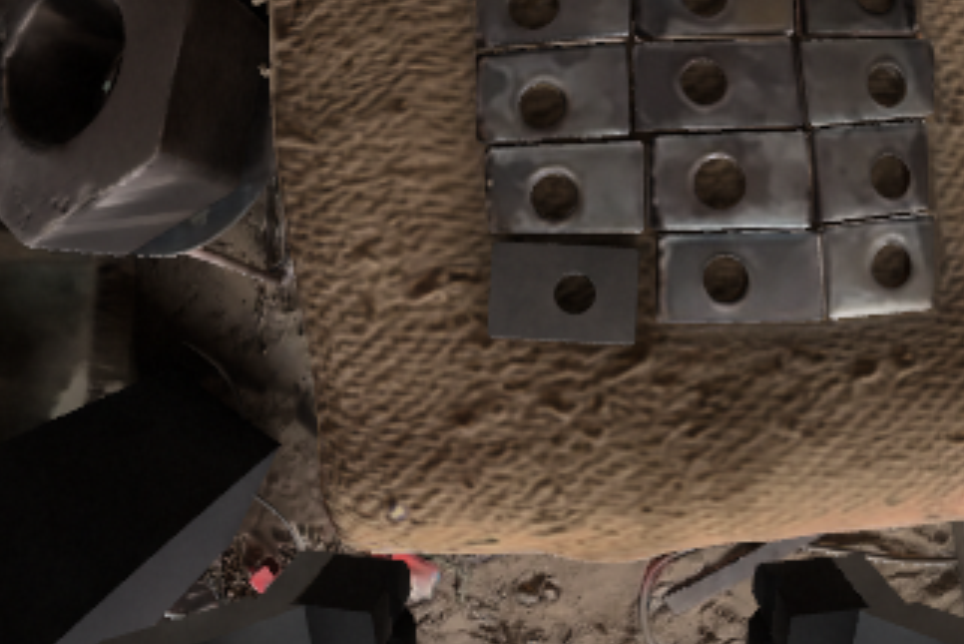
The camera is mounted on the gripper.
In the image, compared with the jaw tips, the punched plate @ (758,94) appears higher.
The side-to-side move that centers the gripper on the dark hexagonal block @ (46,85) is 10 inches to the left.
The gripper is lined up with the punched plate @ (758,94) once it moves 2 inches to the right and 3 inches up.
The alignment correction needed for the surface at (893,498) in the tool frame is 4 inches to the right and 1 inch down.
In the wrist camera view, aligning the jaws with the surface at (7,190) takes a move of 10 inches to the left and 3 inches up.
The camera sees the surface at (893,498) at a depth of 7 inches.
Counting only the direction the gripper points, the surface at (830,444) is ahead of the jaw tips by 3 inches.
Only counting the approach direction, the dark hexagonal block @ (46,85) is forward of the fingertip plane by 7 inches.
